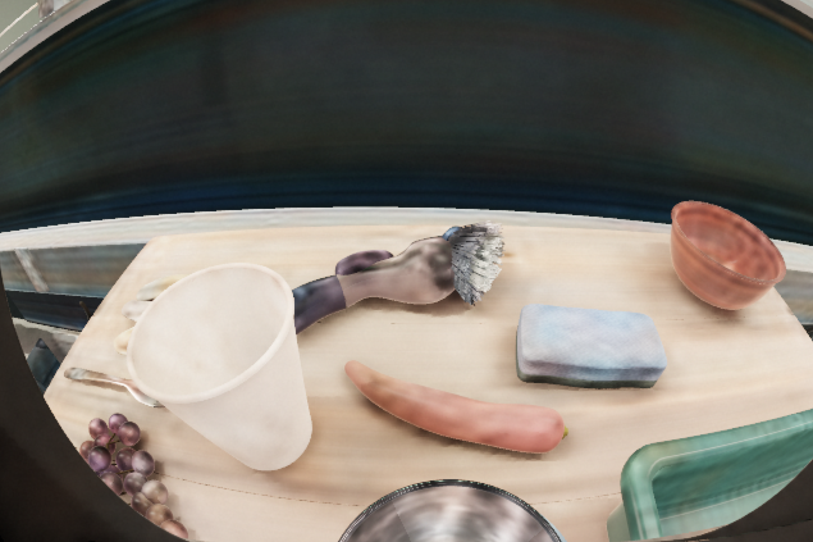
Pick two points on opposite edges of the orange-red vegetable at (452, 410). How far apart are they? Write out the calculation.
Real span ≈ 2.7 cm
Endpoints: (447, 436), (457, 394)
Span in the image = √((457 − 447)² + (436 − 394)²) = 43 px
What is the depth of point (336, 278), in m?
0.309
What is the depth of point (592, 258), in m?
0.381
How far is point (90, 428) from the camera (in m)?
0.203
